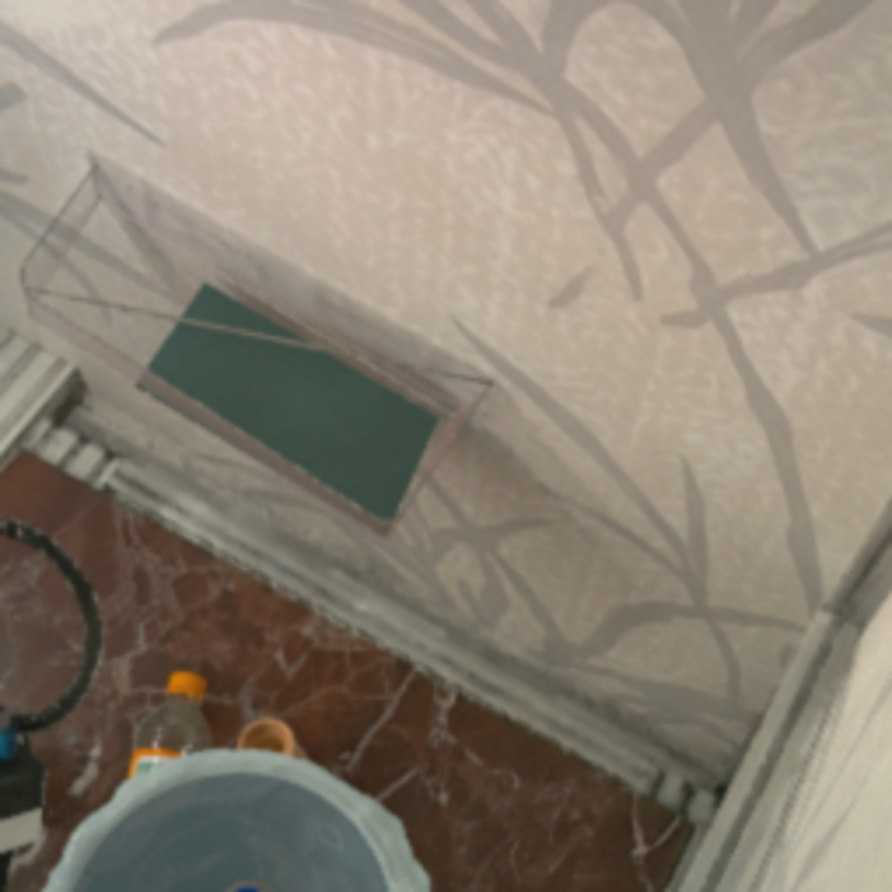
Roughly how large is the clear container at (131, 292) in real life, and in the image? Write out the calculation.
True size: about 34.3 cm
Opposite edges: (56, 220), (438, 461)
Size in pixels = sqrt((438 - 56)^2 + (461 - 220)^2) = 452 px
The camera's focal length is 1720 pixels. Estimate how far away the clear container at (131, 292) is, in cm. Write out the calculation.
Distance = focal length * true size / size in pixels = 1720 * 34.3 / 452 = 130.5 cm
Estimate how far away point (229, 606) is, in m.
1.52
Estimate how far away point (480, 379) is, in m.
1.23
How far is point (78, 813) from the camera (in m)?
1.42
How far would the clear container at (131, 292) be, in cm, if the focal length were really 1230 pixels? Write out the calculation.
Distance = focal length * true size / size in pixels = 1230 * 34.3 / 452 = 93.3 cm
